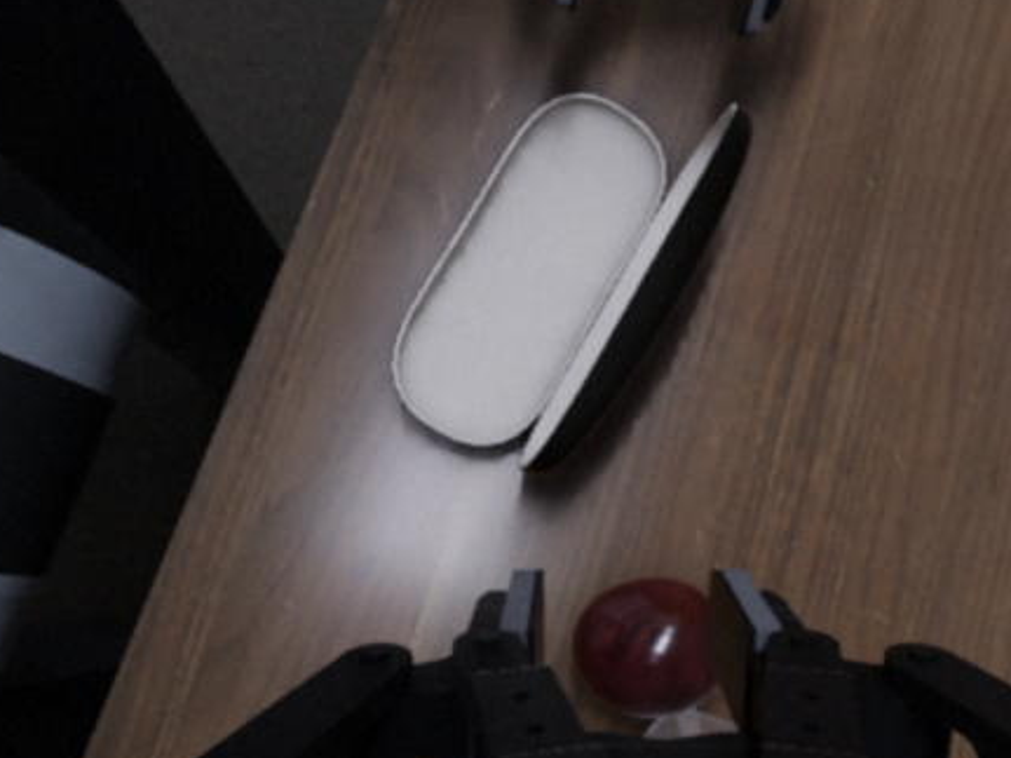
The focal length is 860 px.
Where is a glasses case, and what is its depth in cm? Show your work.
Pixel: (503, 334)
Edges: (459, 443), (651, 129)
Apparent size = √((651 − 459)² + (443 − 129)²) = 368 px
True size ≈ 16.4 cm
Distance = focal length × true size / apparent size = 860 × 16.4 / 368 = 38.3 cm
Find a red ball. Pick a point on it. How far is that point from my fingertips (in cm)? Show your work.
Where the fingertips would meet: at (628, 620), depth ≈ 18.9 cm
Red ball: at (660, 618), depth ≈ 32.4 cm
Ahead = object depth − fingertip depth = 32.4 − 18.9 = 13.5 cm
Right of the fingertips ≈ 2.2 cm
Down from the fingertips ≈ 2.2 cm
Straight-line distance = √(ahead² + right² + down²) = √(13.5² + 2.2² + 2.2²) = 13.9 cm
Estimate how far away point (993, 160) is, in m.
0.41
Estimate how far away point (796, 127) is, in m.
0.41
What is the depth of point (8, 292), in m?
0.56
